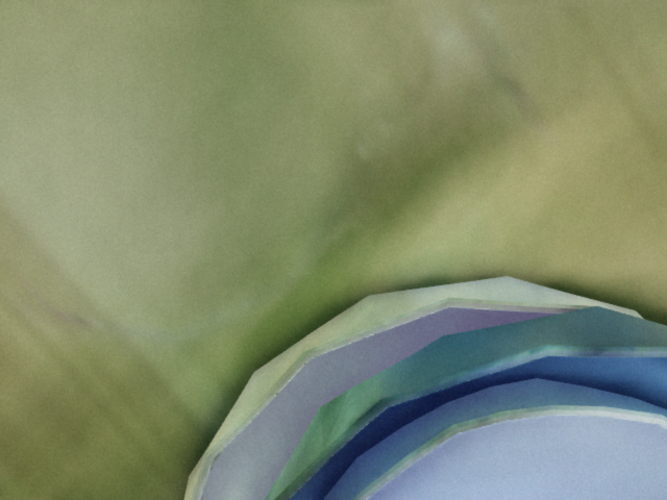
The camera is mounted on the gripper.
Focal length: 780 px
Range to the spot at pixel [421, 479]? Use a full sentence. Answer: The range from the camera to the spot at pixel [421, 479] is 16.9 centimeters.
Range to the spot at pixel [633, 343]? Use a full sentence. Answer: The range from the camera to the spot at pixel [633, 343] is 15.0 centimeters.
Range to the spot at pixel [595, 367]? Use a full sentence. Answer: The range from the camera to the spot at pixel [595, 367] is 16.6 centimeters.
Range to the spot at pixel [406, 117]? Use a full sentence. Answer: The range from the camera to the spot at pixel [406, 117] is 16.7 centimeters.
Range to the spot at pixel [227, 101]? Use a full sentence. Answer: The range from the camera to the spot at pixel [227, 101] is 16.4 centimeters.
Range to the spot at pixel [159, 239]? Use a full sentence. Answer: The range from the camera to the spot at pixel [159, 239] is 17.3 centimeters.
